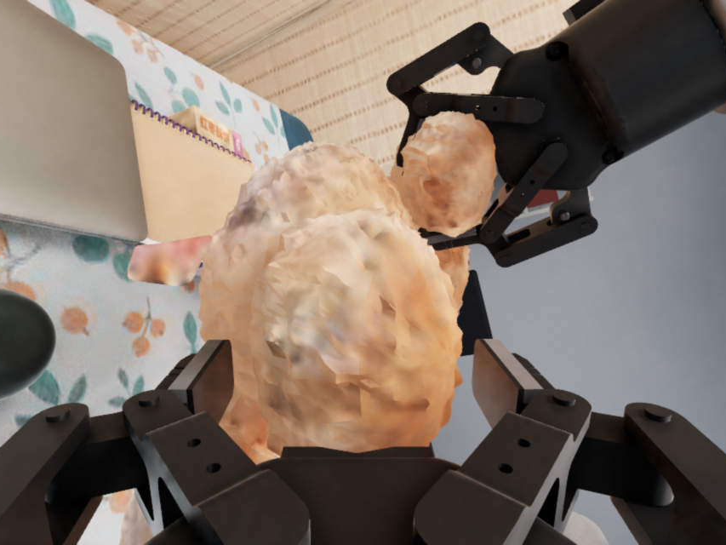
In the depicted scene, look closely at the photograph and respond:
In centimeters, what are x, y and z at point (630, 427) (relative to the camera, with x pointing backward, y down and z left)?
(-9.7, 3.5, -6.0)

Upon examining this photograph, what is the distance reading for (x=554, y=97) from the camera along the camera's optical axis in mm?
226

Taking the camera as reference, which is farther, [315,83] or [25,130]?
[315,83]

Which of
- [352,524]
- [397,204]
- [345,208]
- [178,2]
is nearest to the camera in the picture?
[352,524]

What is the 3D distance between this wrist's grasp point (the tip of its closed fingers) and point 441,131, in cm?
13.9

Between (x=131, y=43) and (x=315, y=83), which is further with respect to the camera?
(x=315, y=83)

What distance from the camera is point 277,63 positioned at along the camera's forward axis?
3.630 feet

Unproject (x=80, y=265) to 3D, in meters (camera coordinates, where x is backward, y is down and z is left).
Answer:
(-0.372, -0.007, 0.261)

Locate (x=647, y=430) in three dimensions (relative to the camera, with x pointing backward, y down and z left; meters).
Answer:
(-0.093, 0.034, -0.061)

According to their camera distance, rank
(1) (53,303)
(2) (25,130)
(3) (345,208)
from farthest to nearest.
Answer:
(1) (53,303)
(2) (25,130)
(3) (345,208)

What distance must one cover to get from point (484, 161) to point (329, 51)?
98.2 centimetres

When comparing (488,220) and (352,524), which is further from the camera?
(488,220)

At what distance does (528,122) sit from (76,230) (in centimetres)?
34.5

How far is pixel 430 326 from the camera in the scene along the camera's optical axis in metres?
0.11

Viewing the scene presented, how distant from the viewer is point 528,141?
23.7 cm

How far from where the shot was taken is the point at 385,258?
0.11m

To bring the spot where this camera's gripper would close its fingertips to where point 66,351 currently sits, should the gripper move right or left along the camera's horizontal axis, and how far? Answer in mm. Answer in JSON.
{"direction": "left", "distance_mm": 249}

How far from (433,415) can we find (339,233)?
5.4cm

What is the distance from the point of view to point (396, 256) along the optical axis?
113mm

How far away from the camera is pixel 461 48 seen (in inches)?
8.85

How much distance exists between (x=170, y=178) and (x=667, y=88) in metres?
0.43

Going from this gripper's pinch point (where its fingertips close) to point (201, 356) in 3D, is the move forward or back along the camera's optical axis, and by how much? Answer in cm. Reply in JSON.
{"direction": "back", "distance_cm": 2.7}

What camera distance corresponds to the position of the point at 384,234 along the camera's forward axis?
11.7 cm

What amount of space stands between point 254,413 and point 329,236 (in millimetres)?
109

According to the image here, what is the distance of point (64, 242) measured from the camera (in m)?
0.36

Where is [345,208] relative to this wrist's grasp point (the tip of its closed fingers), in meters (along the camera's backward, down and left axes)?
(-0.016, -0.057, 0.003)

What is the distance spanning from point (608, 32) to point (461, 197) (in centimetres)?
9.7
